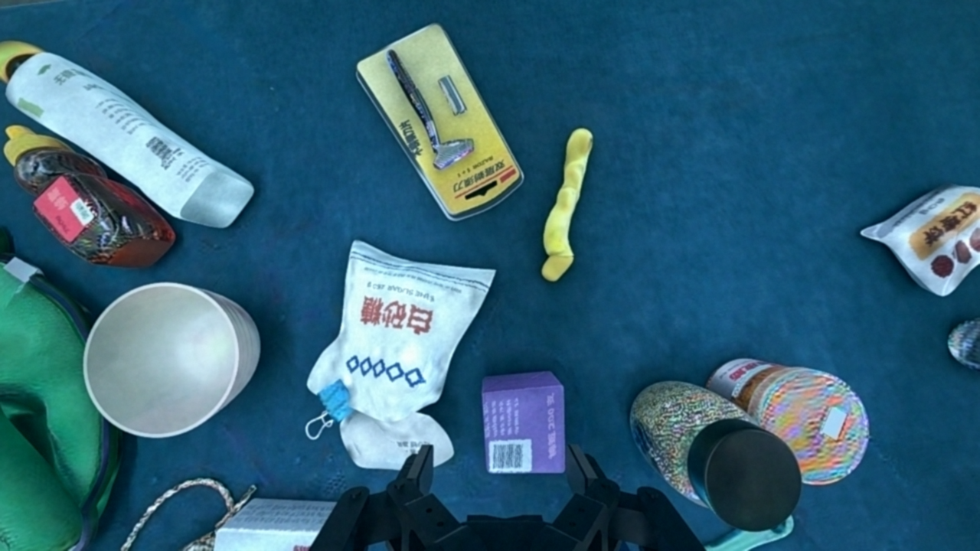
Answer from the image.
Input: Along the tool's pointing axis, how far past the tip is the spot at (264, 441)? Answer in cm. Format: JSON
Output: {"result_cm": 10.3}
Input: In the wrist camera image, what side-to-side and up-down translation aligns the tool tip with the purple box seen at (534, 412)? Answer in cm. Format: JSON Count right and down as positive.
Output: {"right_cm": 3.0, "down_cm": -0.5}
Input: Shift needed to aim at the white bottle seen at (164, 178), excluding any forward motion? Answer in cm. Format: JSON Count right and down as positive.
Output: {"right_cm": -27.0, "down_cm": -19.5}
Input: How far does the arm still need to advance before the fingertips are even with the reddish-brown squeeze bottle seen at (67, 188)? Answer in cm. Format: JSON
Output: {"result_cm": 5.1}
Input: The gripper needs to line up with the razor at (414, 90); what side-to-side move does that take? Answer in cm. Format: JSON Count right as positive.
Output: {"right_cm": -7.7}
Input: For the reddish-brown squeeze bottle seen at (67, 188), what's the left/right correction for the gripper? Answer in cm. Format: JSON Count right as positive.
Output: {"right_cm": -35.8}
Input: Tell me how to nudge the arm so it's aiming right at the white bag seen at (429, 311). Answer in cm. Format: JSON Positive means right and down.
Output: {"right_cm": -5.7, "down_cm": -8.7}
